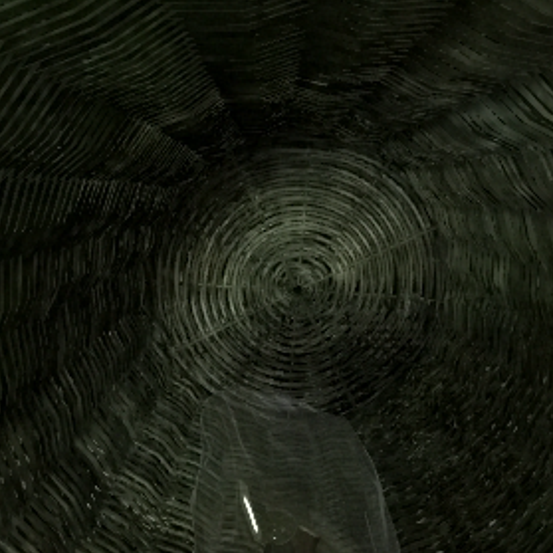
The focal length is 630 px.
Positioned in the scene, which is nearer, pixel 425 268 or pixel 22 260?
pixel 22 260

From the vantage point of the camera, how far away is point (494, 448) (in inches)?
11.74

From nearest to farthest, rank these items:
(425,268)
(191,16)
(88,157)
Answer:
(191,16)
(88,157)
(425,268)

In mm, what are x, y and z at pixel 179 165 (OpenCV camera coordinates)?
(-46, -51, 312)

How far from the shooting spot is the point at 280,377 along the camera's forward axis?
395 millimetres

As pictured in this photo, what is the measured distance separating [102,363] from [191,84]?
15.3cm

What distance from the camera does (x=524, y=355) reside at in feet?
1.007

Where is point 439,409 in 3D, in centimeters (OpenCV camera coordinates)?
(9.2, 7.6, 34.9)

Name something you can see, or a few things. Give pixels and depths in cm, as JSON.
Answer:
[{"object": "woven wicker basket", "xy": [34, 137], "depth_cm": 16.6}]

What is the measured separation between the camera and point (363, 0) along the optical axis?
0.484ft

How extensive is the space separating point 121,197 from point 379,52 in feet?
0.431

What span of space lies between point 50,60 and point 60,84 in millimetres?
15

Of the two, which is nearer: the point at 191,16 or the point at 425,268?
the point at 191,16

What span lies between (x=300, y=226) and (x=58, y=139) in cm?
20.4

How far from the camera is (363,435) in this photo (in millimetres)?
376

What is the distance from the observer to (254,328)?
0.386 m

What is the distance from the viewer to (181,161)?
12.13 inches

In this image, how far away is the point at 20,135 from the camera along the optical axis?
16.1cm
